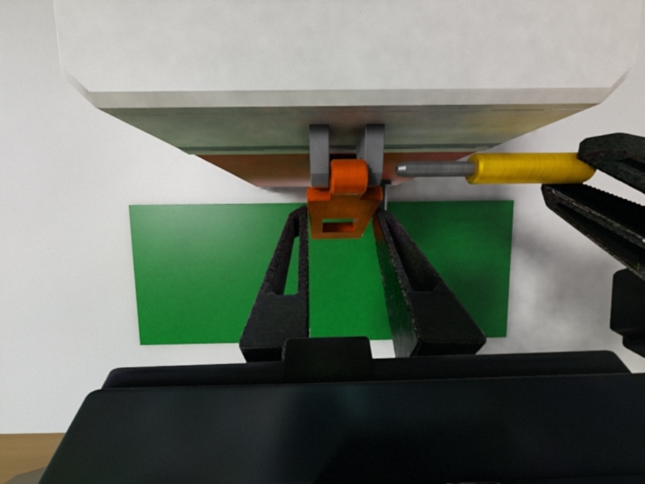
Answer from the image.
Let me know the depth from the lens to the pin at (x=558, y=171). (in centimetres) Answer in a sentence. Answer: From the viewpoint of this photo, the pin at (x=558, y=171) is 9.7 cm away.
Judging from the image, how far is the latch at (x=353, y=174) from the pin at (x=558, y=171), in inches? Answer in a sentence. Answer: The latch at (x=353, y=174) and the pin at (x=558, y=171) are 3.2 in apart.
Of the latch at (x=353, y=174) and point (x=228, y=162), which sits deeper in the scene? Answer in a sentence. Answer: Between the latch at (x=353, y=174) and point (x=228, y=162), the more distant from the lens is point (x=228, y=162).
